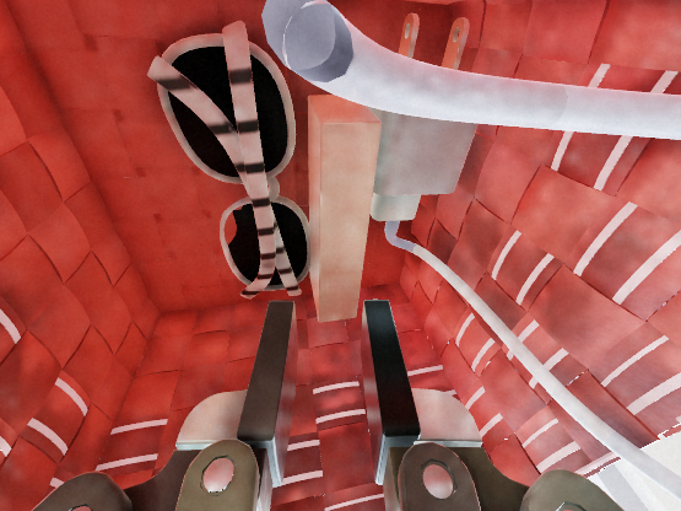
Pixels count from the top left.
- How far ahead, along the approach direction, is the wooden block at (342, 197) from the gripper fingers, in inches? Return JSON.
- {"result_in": 0.4}
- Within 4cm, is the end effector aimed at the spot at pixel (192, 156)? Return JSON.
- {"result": false}
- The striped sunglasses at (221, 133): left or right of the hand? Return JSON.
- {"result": "left"}
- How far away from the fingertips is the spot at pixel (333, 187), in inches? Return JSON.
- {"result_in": 1.7}
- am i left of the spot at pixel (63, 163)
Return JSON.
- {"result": false}
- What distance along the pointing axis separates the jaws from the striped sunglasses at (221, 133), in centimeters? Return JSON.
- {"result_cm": 1.2}
